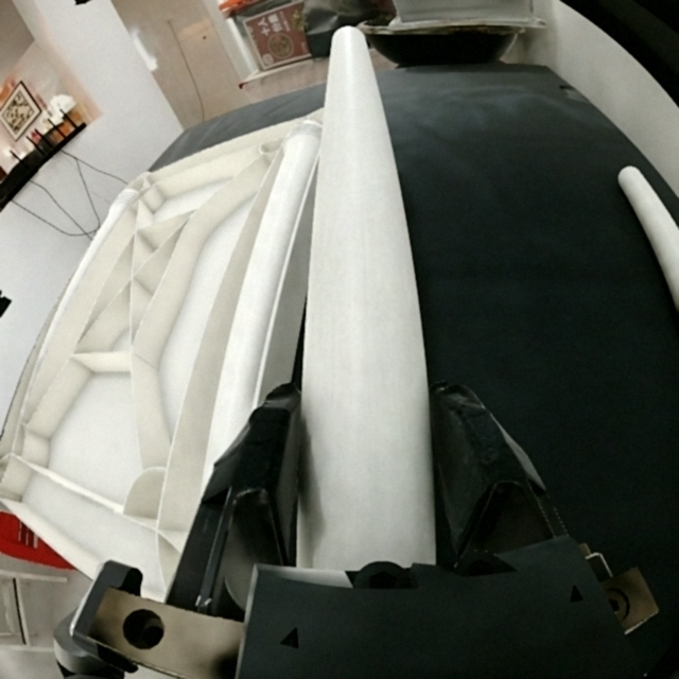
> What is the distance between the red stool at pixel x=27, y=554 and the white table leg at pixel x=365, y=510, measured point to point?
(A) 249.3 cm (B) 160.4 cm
B
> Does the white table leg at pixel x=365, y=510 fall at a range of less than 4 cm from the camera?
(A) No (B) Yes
A
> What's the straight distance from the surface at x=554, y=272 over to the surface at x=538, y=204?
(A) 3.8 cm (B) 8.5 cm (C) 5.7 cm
B
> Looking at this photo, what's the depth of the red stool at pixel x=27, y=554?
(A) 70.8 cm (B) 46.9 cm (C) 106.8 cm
A
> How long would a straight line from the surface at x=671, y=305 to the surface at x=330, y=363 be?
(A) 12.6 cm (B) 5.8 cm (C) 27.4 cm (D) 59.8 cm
C
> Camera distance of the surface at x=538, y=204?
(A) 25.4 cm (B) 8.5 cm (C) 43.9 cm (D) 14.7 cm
A
